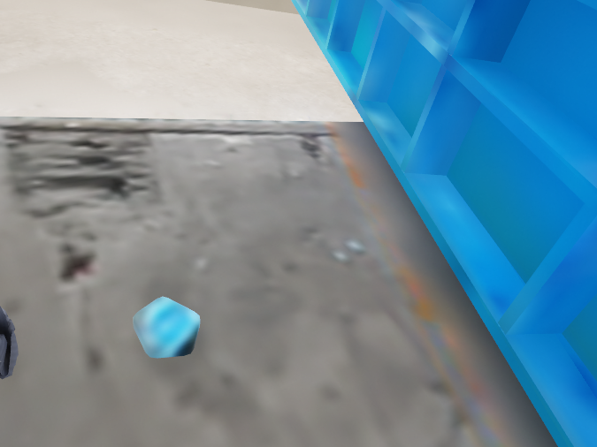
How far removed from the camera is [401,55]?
192 mm

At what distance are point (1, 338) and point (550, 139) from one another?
4.51 inches

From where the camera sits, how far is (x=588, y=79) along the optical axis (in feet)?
0.370

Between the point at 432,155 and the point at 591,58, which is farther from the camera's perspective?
the point at 432,155

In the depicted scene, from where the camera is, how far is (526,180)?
0.426 feet

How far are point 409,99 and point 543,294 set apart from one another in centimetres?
10.3

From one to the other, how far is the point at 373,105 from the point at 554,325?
0.378 feet

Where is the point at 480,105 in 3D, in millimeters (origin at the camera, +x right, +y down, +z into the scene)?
(55, -36, 150)

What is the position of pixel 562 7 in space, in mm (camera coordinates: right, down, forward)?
(64, -52, 121)

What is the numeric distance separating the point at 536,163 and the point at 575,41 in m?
0.029

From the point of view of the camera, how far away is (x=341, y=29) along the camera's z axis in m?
0.237

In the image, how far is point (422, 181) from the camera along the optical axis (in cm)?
15.9

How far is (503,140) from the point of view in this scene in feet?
0.456

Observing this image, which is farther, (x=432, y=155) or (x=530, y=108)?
(x=432, y=155)

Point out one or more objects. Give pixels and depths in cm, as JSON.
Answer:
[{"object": "small blue chip", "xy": [171, 325], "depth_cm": 12.2}]

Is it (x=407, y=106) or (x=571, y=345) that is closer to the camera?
(x=571, y=345)

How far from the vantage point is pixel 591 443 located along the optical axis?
9.4cm

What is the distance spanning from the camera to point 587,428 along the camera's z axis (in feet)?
0.316
